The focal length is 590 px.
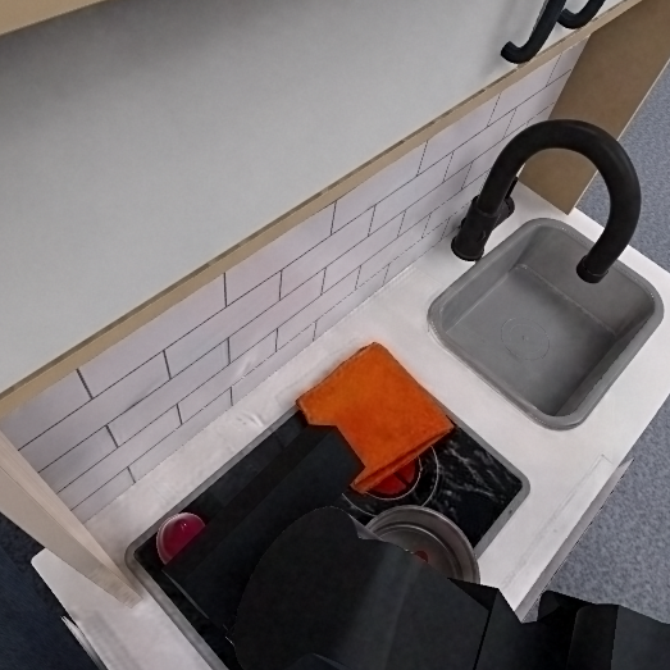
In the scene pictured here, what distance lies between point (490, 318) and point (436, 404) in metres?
0.197

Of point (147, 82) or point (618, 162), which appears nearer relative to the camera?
point (147, 82)

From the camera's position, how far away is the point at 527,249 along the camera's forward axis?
70.1 cm

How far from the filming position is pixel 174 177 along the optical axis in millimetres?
174

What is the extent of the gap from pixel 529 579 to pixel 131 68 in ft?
1.496

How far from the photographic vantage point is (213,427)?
19.46 inches

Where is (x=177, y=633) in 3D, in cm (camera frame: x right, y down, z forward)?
(-11.1, 21.0, 40.8)

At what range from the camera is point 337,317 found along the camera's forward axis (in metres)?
0.558

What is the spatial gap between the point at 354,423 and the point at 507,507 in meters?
0.146

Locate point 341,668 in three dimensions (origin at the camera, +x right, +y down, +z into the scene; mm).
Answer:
(2, 93, 161)

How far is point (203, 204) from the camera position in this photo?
0.192 m

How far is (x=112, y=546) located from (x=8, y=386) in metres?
0.298

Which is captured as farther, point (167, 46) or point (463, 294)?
point (463, 294)

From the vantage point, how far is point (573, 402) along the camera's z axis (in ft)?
1.906

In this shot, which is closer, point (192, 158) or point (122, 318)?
point (192, 158)

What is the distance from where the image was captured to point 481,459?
504 millimetres

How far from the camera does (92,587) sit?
1.369 ft
